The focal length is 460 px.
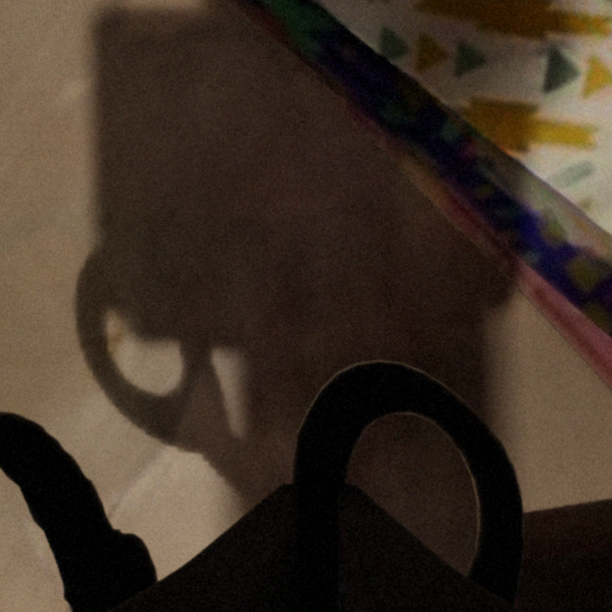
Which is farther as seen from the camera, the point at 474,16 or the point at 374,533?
the point at 474,16

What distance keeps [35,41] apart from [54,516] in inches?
4.65

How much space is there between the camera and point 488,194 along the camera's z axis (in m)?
0.116

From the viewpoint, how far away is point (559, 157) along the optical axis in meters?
0.111

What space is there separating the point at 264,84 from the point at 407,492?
0.116 m

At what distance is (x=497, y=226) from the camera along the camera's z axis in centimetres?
11.6

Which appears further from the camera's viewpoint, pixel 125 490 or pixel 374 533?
pixel 125 490

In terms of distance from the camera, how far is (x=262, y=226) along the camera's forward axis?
0.398 ft

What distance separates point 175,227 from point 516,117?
92 millimetres

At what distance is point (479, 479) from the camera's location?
0.209ft

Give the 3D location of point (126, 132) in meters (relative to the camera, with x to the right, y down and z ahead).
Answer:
(-0.047, -0.046, 0.120)

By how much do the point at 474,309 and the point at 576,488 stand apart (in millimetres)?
57

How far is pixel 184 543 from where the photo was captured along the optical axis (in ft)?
0.421

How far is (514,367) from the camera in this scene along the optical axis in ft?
0.401

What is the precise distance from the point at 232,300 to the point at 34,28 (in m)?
0.088

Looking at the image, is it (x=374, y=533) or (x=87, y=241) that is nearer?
(x=374, y=533)

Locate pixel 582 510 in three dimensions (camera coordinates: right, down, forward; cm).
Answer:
(7.6, 5.6, 12.5)

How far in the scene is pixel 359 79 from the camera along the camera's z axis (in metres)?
0.114

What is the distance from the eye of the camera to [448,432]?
0.206 feet

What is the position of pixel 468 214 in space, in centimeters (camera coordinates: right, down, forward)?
(4.3, -2.4, 11.8)

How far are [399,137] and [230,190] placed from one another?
46mm
